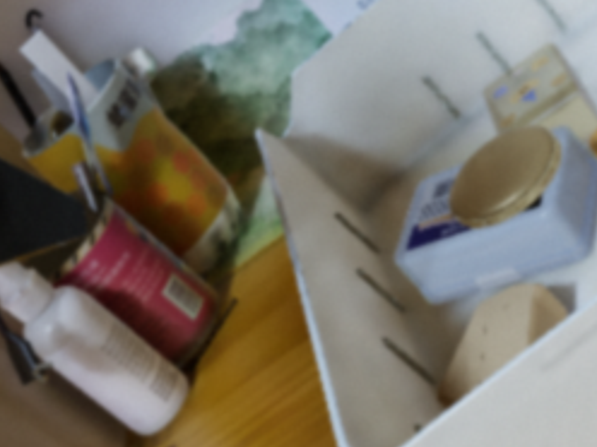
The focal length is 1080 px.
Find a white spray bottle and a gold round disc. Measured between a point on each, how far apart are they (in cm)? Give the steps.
White spray bottle: pixel (128, 390), depth ~ 60.6 cm
Gold round disc: pixel (480, 193), depth ~ 47.0 cm
Offset in the image plane ~ 20.9 cm
Depth offset = 60.6 - 47.0 = 13.6 cm
Total distance = sqrt(offset in the image plane**2 + depth offset**2) = sqrt(20.9**2 + 13.6**2) = 24.9 cm
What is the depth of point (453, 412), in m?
0.323
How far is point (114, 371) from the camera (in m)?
0.600
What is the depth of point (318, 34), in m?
0.739
